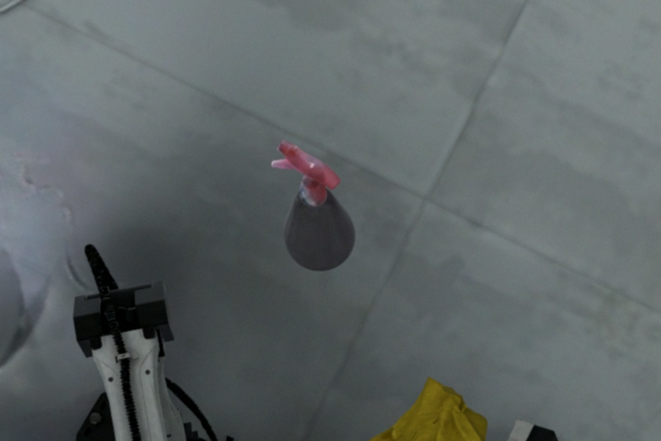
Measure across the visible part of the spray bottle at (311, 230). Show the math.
Physical size ≈ 8.5 cm
Endpoints: (283, 235), (353, 224)
Apparent size = √((353 − 283)² + (235 − 224)²) = 71 px
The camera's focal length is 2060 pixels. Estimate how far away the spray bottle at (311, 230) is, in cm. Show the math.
Depth = focal length × physical size / apparent size = 2060 × 8.5 / 71 = 246.6 cm
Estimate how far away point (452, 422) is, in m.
2.231
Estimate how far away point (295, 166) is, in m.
2.308
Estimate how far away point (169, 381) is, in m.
2.289
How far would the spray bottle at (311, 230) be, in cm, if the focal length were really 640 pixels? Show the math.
Depth = focal length × physical size / apparent size = 640 × 8.5 / 71 = 76.6 cm
